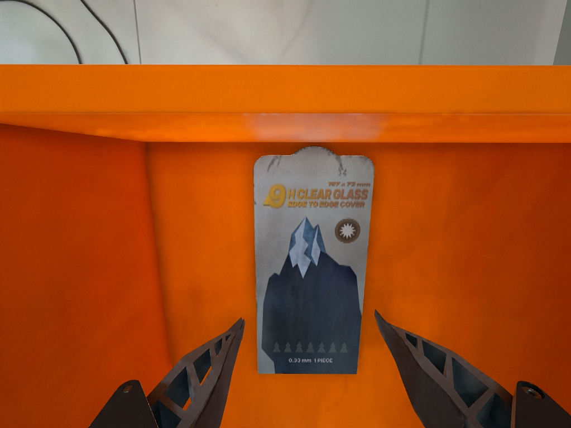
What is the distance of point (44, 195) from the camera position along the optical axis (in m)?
0.086

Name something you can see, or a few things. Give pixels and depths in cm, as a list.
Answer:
- screen protector package (313, 298): 16.6 cm

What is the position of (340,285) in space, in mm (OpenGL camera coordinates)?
(38, -49, -164)

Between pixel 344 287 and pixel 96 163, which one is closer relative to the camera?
pixel 96 163

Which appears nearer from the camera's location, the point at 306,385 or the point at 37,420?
the point at 37,420

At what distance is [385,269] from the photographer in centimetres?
16.4

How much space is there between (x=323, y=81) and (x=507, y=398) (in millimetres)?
121

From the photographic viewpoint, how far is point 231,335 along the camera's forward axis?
0.132m

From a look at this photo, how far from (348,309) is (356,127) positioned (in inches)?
5.18

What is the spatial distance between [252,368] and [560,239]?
23.2cm

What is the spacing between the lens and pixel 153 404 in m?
0.085

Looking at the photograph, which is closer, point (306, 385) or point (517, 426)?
point (517, 426)

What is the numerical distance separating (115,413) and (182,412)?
21 mm

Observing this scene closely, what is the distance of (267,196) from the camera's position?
0.150 metres

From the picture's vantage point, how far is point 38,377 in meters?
0.084

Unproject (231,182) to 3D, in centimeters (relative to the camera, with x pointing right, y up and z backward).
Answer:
(-3.4, 2.0, -15.1)

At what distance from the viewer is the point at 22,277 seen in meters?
0.079

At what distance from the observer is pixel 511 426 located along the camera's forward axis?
72 millimetres
